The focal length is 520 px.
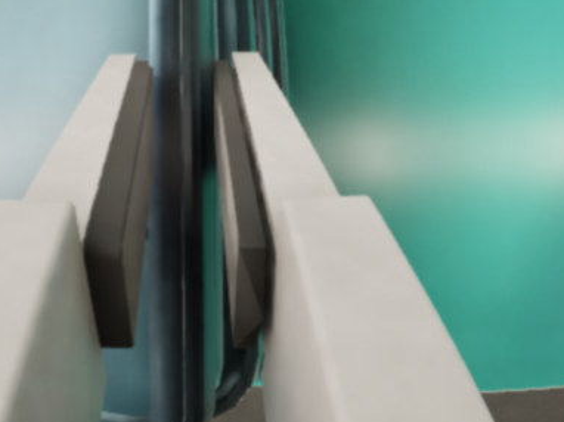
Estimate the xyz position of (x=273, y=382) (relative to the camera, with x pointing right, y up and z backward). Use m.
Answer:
(0.000, -0.014, -0.041)

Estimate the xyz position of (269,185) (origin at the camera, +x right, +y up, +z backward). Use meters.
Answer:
(-0.001, 0.002, -0.046)

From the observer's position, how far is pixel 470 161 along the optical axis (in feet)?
0.684

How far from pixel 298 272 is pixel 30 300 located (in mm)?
16

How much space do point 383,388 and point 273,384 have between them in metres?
0.018

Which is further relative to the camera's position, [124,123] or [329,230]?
[124,123]

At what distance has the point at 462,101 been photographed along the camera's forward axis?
21.0cm

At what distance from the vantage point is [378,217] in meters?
0.036

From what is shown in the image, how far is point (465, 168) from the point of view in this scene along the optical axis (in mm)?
209

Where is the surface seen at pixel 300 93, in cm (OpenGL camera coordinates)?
(0.9, 5.1, -22.3)

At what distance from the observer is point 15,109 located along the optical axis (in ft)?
0.285

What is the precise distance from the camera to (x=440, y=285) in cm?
21.0

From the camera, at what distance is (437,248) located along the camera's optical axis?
0.690 ft

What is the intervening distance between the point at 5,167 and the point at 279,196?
6.7 cm

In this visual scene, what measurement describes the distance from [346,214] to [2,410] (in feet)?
0.081

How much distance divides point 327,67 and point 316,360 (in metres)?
0.207

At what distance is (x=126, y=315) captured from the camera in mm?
42

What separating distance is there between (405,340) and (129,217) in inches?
1.02

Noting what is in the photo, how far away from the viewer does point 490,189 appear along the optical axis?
20.7 centimetres
